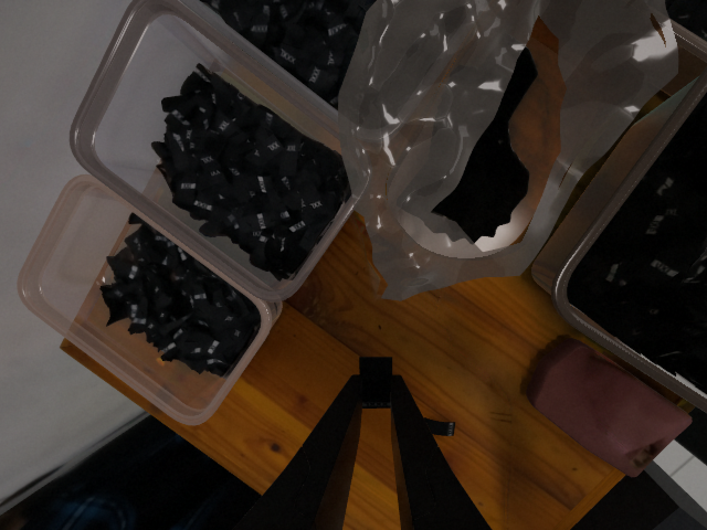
Question: Find the distance between the pink block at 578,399 and the camera. In inches, please. No need to be exact.
Answer: 8

Question: Find the distance between the tub at 57,273 and the camera. In inches, please. No need to be exact.
Answer: 9

Question: Find the distance between the clear tub at 552,267 and the camera. In inches, please. No need to be exact.
Answer: 7

Question: which direction should the robot hand go, and how much, to face the clear tub at 552,267 straight on
In inches, please. No need to be exact.
Answer: right: 4 and up: 1

Question: How far to the side of the end effector does the pink block lie in inches? No need to be exact.
Answer: right: 6

Question: How much lateral travel brings the tool tip in line with the tub at 57,273 in inches? No need to be exact.
Answer: left: 10

